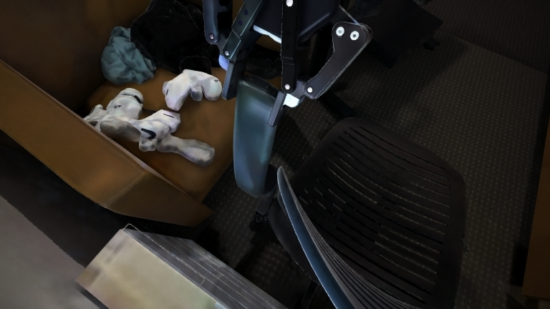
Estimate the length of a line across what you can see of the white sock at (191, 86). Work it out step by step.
Actual span ≈ 17.2 cm
Edges: (164, 94), (218, 79)
Span in the image = √((218 - 164)² + (94 - 79)²) = 56 px
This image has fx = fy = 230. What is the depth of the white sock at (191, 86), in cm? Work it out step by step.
Depth = focal length · actual span / span in the image = 230 · 17.2 / 56 = 70.6 cm
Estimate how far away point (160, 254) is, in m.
0.442
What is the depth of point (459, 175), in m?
0.666
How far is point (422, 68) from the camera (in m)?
1.449
